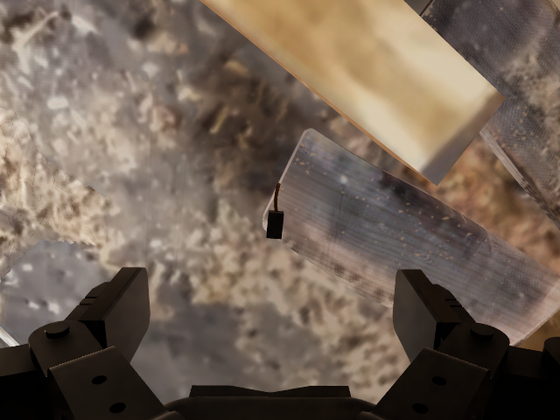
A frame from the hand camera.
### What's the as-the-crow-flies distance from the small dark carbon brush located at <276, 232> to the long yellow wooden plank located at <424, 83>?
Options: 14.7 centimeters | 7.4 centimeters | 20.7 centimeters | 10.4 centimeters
10.4 centimeters

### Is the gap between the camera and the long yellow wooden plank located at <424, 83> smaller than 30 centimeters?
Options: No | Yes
Yes

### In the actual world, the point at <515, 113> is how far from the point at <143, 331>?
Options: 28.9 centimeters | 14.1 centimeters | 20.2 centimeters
20.2 centimeters

